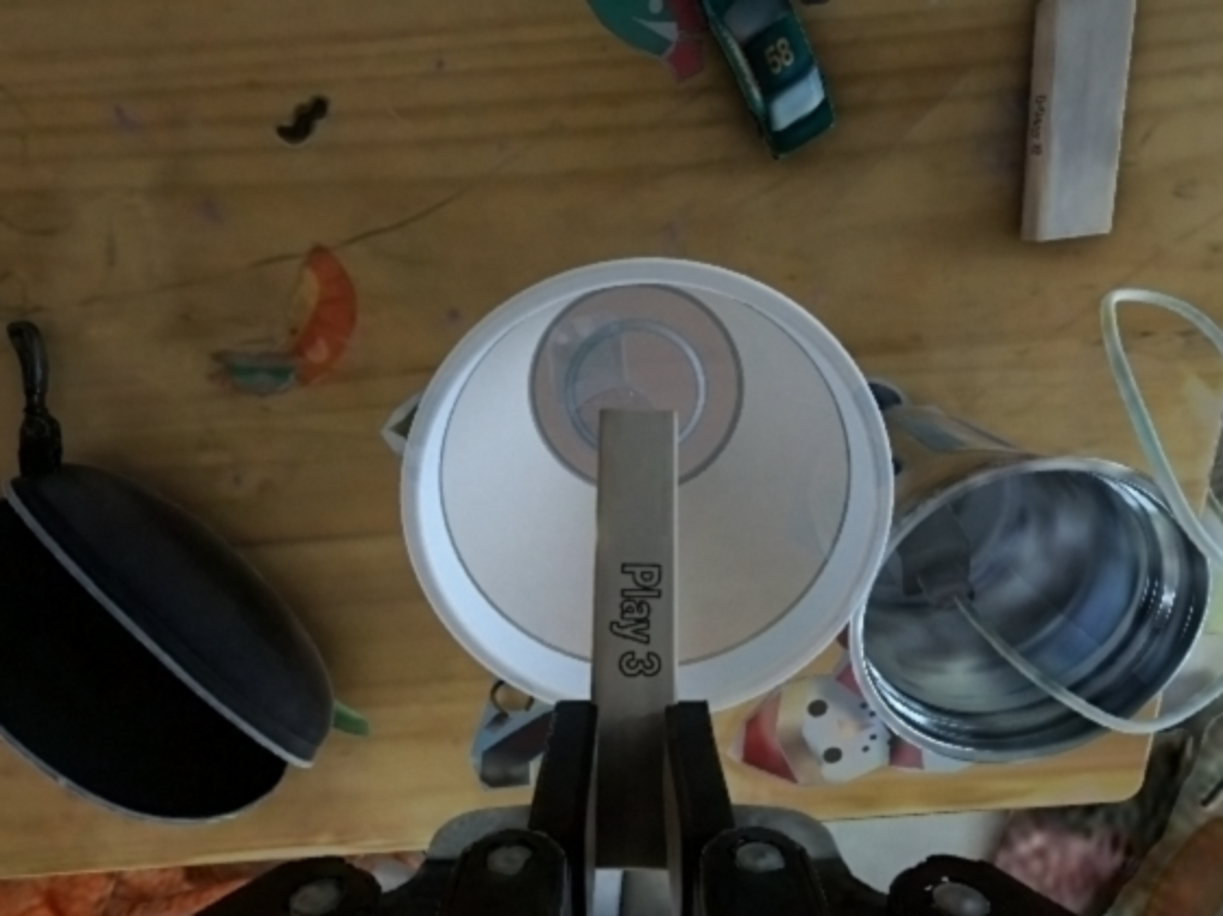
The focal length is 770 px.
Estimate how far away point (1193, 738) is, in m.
1.01
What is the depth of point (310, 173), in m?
0.28
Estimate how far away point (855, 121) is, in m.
0.27
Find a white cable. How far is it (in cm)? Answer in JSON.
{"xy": [1208, 544], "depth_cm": 19.6}
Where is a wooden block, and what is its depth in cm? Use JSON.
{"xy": [1086, 35], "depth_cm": 25.2}
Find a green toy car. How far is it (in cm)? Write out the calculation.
Position in the image: (770, 51)
Edges: (735, 80), (808, 45)
Apparent size = sqrt((808 - 735)^2 + (80 - 45)^2) = 81 px
True size: about 2.5 cm
Distance = focal length * true size / apparent size = 770 * 2.5 / 81 = 23.8 cm
